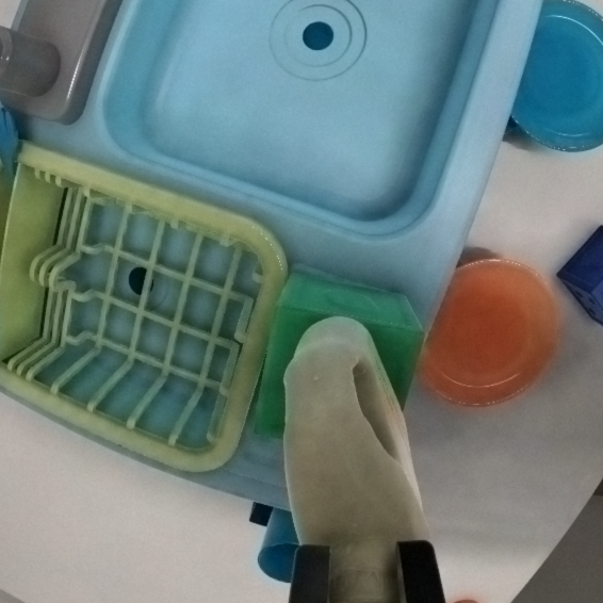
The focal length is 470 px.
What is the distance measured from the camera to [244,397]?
22.5cm

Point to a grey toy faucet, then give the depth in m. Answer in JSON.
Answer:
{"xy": [79, 14], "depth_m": 0.175}

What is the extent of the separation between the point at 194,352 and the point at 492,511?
29.2 cm

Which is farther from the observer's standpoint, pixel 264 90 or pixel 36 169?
pixel 264 90

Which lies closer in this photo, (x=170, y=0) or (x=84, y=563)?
(x=170, y=0)

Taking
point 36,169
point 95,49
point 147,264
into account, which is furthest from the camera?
point 147,264

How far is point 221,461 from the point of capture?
23.7cm

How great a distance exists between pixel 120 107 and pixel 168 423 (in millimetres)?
184

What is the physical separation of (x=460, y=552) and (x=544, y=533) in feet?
0.279

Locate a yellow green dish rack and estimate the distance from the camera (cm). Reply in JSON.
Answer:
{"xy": [32, 210], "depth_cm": 23.2}

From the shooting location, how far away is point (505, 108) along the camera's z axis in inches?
7.37

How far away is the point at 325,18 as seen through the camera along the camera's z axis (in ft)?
0.777

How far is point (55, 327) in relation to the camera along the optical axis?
0.899 ft

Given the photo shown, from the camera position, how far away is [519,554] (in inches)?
15.06

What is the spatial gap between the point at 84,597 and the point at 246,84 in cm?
56.8

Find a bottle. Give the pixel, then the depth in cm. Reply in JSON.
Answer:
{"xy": [347, 426], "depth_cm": 9.1}

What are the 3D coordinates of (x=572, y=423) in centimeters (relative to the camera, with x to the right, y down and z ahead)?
(22.3, 10.8, 33.8)

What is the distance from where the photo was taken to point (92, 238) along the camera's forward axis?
28.0 centimetres

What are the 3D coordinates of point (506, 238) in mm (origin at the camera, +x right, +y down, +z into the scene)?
(142, -42, 300)

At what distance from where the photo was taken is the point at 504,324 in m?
0.274

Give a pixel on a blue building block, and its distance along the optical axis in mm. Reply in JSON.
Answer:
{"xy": [601, 275], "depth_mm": 256}
